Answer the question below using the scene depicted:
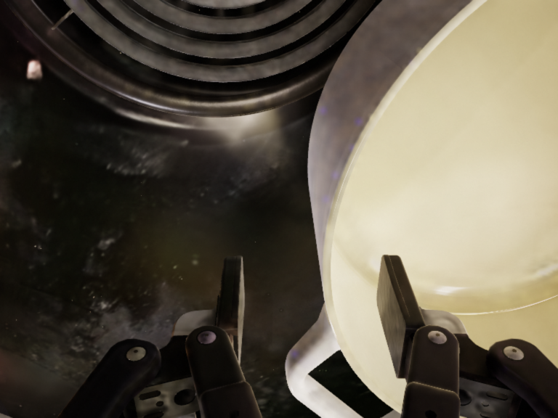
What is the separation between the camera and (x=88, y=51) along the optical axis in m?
0.255

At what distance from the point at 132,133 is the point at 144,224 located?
6.0 cm

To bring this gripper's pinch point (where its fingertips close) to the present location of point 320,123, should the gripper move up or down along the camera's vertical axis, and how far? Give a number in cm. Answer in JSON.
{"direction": "up", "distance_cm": 6.4}

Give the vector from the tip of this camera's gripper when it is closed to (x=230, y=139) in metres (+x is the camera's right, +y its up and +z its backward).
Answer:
(-0.039, 0.063, -0.105)

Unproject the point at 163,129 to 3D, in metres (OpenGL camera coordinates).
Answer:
(-0.065, 0.045, -0.282)

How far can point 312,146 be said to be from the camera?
24.6 cm

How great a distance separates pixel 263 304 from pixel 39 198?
15.9cm

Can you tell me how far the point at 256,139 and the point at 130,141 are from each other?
2.80 inches

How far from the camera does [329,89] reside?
23.6 centimetres

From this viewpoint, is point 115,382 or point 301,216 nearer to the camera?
point 115,382

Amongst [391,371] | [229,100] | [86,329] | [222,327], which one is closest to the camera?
[222,327]

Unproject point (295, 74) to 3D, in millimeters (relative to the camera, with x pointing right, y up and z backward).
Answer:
(9, 73, -272)

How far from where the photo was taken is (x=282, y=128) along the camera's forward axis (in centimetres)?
28.9

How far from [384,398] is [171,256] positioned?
16.1cm

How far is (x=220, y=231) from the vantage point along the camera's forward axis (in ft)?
1.046

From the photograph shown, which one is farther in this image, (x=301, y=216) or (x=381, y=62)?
(x=301, y=216)

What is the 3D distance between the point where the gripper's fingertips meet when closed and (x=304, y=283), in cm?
16.4

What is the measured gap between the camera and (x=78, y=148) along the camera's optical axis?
28.2cm

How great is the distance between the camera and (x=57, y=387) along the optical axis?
0.370 metres

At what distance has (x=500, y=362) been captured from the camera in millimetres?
128

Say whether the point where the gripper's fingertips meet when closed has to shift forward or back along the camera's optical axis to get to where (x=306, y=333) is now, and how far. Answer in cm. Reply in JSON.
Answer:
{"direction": "forward", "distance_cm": 5.0}

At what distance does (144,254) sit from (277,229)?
8.7 cm

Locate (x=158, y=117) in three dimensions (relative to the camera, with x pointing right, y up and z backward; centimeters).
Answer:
(-6.7, 5.1, -27.9)

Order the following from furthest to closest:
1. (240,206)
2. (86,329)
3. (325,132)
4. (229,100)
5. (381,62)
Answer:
(86,329) > (240,206) > (229,100) > (325,132) > (381,62)

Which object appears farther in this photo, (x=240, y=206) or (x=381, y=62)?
(x=240, y=206)

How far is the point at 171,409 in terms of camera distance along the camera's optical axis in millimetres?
136

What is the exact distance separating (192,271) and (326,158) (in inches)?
6.36
